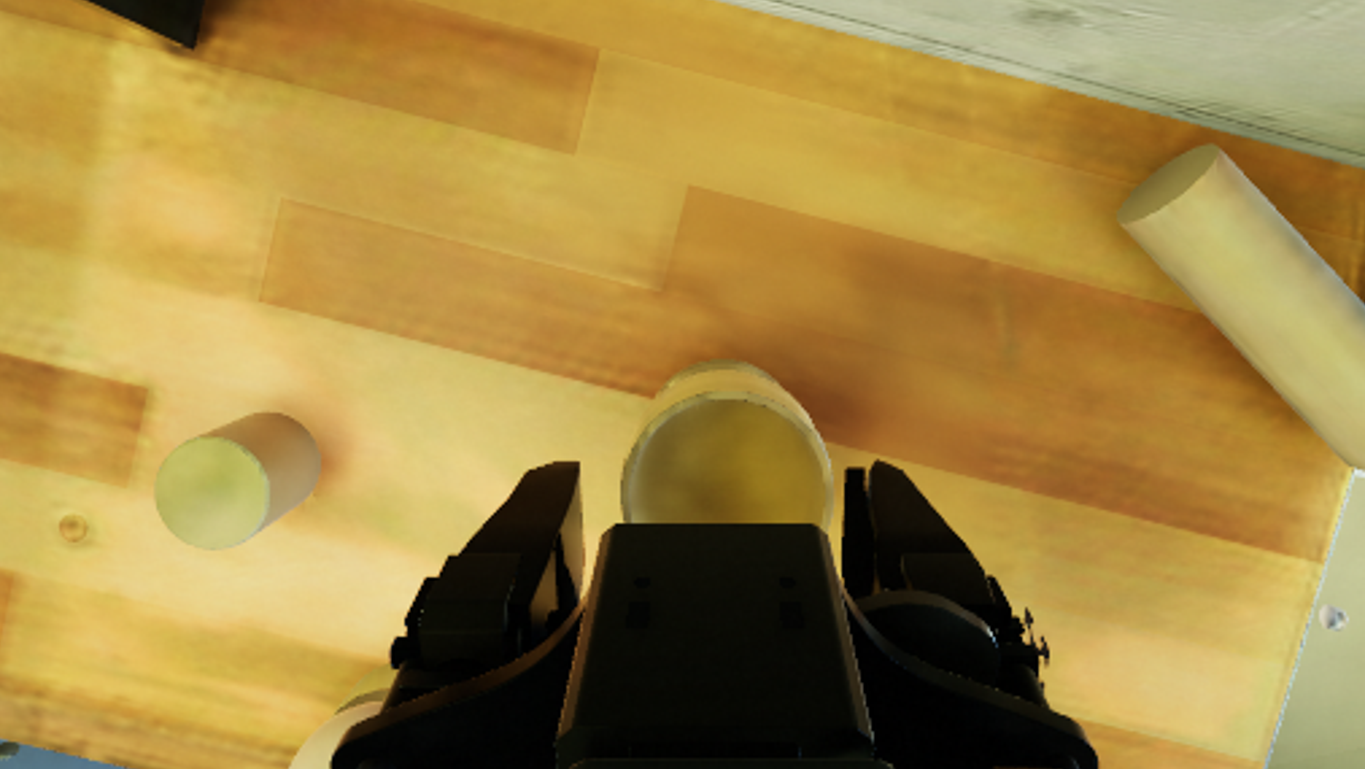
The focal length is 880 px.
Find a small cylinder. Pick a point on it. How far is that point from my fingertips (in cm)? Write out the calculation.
Where the fingertips would meet: at (710, 502), depth ~ 18.0 cm
Small cylinder: at (200, 500), depth ~ 21.4 cm
Forward = object depth - fingertip depth = 21.4 - 18.0 = 3.4 cm
Right of the fingertips ~ -12.4 cm
Down from the fingertips ~ 0.8 cm
Straight-line distance = sqrt(forward**2 + right**2 + down**2) = sqrt(3.4**2 + (-12.4)**2 + 0.8**2) = 12.9 cm
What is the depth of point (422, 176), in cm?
23.9
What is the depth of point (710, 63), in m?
0.237
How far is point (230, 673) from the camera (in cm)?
24.8
